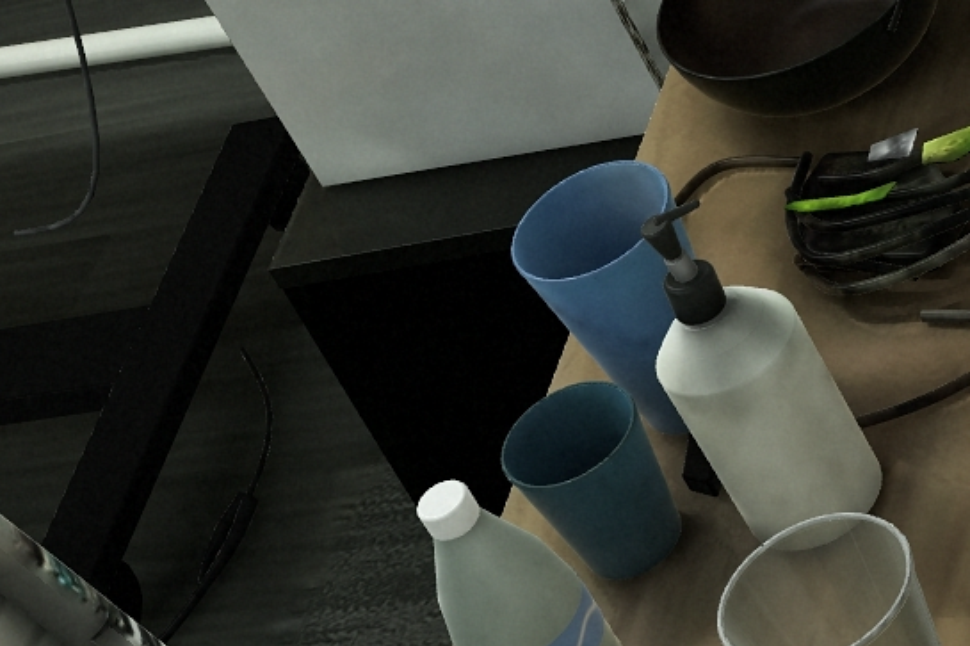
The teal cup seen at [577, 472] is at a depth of 7 ft.
